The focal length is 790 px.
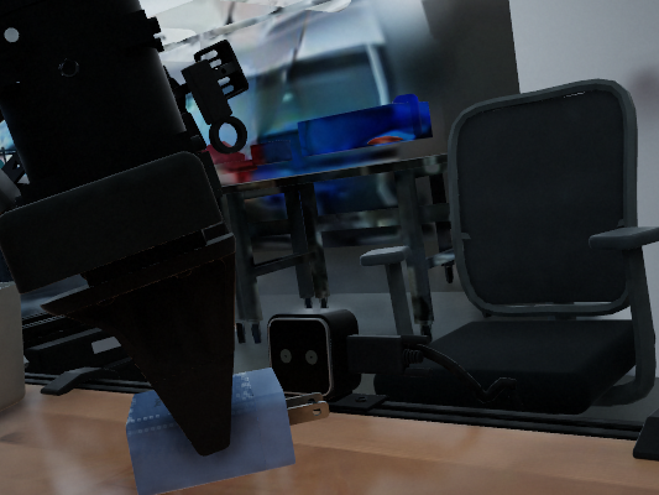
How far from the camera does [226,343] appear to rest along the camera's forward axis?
25.4 centimetres

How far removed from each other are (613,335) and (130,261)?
165.6cm

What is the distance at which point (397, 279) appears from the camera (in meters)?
1.950

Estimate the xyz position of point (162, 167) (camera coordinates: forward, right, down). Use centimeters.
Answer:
(19.8, -4.2, -2.0)

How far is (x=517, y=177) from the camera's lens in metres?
2.017

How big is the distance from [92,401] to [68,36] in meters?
0.334

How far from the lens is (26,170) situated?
0.873 ft

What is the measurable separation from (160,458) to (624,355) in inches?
61.19

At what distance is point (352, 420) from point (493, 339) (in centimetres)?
150.8

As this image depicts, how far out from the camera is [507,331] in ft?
6.330

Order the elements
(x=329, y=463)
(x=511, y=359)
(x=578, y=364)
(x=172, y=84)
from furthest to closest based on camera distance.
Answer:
(x=511, y=359) > (x=578, y=364) > (x=172, y=84) > (x=329, y=463)

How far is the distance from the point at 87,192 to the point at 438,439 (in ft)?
0.743

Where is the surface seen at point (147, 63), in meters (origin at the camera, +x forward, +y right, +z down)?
(0.265, -0.061, -0.062)

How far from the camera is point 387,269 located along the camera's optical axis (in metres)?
1.955

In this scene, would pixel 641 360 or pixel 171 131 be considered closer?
pixel 171 131

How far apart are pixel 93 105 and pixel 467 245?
74.03 inches

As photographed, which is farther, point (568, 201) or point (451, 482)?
point (568, 201)

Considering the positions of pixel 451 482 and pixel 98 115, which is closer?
pixel 98 115

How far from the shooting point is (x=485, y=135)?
6.817 ft

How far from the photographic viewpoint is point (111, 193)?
0.639ft

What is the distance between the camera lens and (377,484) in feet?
1.065

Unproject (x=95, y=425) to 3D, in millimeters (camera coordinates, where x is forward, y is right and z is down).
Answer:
(470, -139, 106)

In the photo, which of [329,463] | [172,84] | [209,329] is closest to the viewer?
[209,329]
